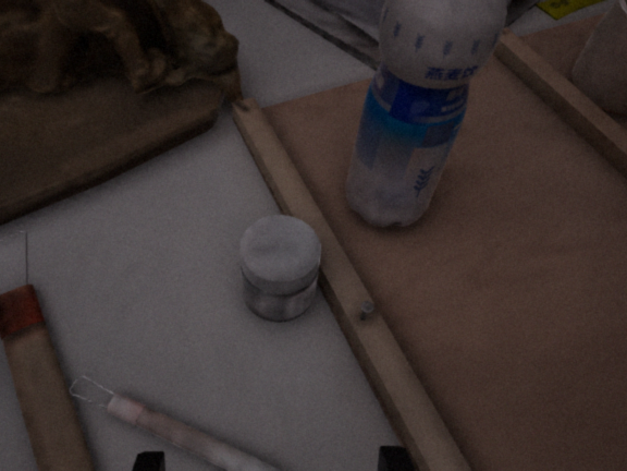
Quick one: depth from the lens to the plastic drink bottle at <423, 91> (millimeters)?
284 mm.

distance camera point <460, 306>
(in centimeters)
35.3 cm.

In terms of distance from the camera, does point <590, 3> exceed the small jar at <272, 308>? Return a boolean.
True

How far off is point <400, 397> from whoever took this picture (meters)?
0.297 m.

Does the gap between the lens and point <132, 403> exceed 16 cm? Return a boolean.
True

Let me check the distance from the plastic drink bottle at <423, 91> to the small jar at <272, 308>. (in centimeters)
15.6 cm.

